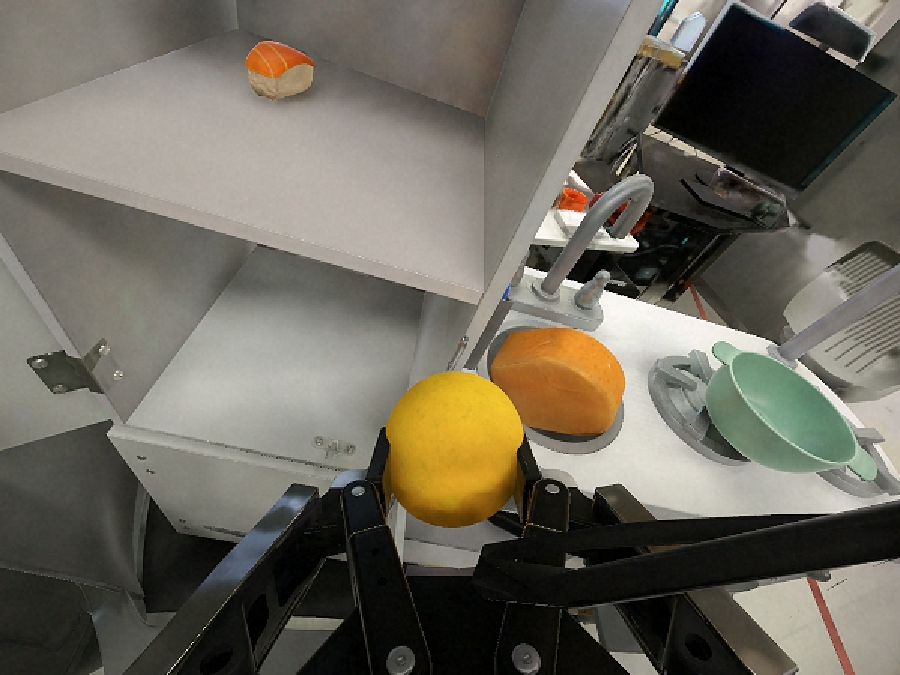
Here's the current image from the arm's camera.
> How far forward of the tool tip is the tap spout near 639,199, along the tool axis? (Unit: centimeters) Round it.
Still 28cm.
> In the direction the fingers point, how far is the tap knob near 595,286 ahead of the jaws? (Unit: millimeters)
Roughly 285mm ahead of the tips.
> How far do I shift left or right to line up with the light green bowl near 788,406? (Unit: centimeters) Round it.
Looks like 35cm to the right.
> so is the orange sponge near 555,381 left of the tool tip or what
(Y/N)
N
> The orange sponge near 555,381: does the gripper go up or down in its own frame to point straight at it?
The gripper should go down.
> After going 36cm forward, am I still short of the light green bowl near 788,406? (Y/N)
N
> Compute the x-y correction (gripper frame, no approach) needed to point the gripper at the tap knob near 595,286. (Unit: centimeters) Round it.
Move the gripper 17cm to the right and 2cm up.
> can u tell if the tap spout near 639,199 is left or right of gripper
The tap spout near 639,199? right.
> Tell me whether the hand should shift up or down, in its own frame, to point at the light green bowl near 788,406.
Shift down.
